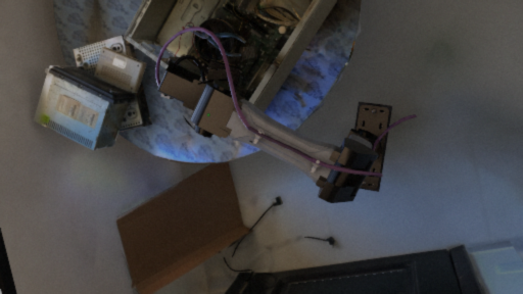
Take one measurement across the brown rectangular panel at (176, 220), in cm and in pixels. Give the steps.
True size ≈ 30.4 cm
Edges: (160, 192), (201, 263)
Size in pixels = √((201 - 160)² + (263 - 192)²) = 82 px
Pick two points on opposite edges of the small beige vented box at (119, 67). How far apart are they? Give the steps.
True size ≈ 8.3 cm
Edges: (113, 84), (125, 55)
Size in pixels = √((125 - 113)² + (84 - 55)²) = 31 px
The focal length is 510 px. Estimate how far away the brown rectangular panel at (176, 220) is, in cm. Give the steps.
Distance = focal length · true size / size in pixels = 510 · 30.4 / 82 = 189.1 cm
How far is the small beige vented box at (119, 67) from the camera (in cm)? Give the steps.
Distance = focal length · true size / size in pixels = 510 · 8.3 / 31 = 136.5 cm
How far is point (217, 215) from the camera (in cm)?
195.2
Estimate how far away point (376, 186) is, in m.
1.22
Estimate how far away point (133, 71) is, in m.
1.30
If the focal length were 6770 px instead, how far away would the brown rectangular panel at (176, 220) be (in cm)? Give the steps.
Distance = focal length · true size / size in pixels = 6770 · 30.4 / 82 = 2509.9 cm
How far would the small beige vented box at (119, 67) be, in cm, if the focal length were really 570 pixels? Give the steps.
Distance = focal length · true size / size in pixels = 570 · 8.3 / 31 = 152.6 cm
